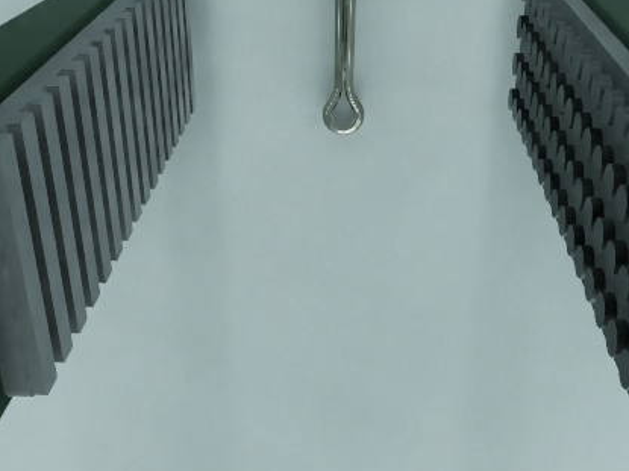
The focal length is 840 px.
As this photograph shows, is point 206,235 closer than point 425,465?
Yes

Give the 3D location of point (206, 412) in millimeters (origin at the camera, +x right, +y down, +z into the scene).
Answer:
(-22, 37, 174)

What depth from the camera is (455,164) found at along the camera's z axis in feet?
0.470

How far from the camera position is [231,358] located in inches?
6.58

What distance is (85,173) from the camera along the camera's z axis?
76 millimetres

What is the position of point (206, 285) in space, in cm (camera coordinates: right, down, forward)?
(-2.0, 0.9, 15.9)

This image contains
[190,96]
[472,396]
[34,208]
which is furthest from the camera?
[472,396]

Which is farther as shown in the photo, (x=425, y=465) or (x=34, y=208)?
(x=425, y=465)

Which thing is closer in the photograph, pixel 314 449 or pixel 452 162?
pixel 452 162

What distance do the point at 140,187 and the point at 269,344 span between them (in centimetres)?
7.5

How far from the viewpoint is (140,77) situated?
9.3 centimetres

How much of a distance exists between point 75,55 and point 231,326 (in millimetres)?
95

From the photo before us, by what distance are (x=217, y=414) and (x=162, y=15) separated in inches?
3.79

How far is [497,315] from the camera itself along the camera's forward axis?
0.157 meters

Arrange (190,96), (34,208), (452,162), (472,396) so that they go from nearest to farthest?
(34,208) < (190,96) < (452,162) < (472,396)

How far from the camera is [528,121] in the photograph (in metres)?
0.107

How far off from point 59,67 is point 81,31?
1.1 centimetres

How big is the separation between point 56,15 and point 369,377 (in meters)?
0.104

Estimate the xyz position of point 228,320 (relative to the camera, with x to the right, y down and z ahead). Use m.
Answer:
(-0.017, 0.016, 0.163)

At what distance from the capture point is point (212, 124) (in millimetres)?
143

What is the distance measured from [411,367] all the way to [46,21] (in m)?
0.106

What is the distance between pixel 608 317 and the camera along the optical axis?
0.233ft

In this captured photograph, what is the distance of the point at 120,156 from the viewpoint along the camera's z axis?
0.281 ft
